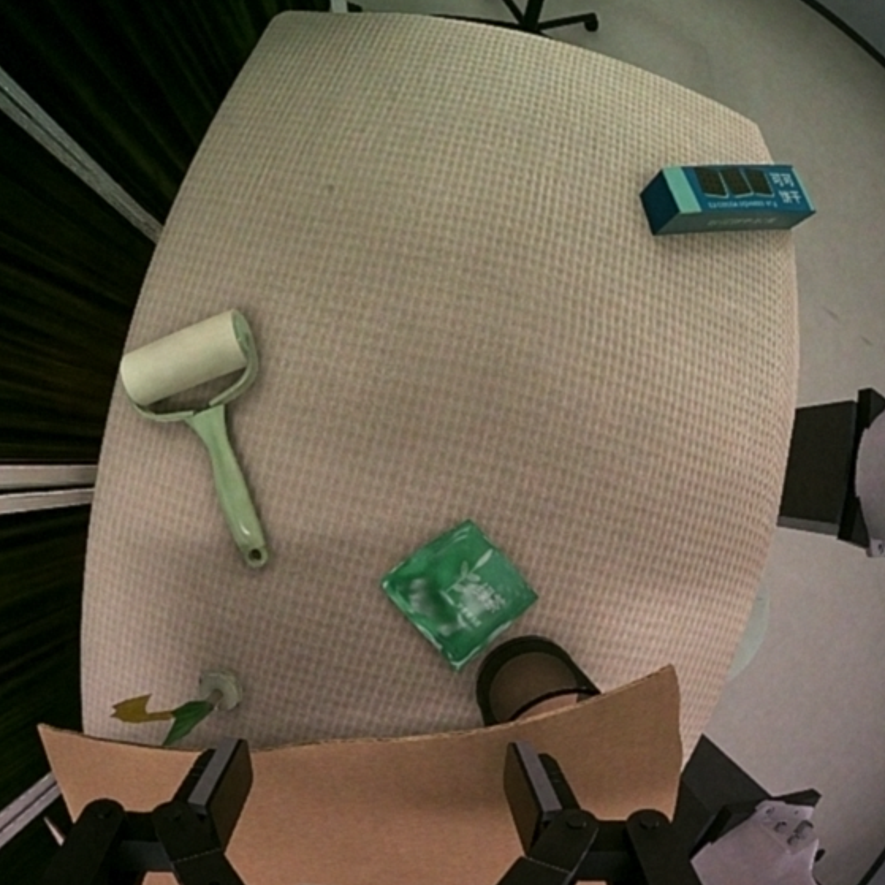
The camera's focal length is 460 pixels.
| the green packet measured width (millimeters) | 84 |
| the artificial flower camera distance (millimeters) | 323 |
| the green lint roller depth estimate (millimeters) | 306 |
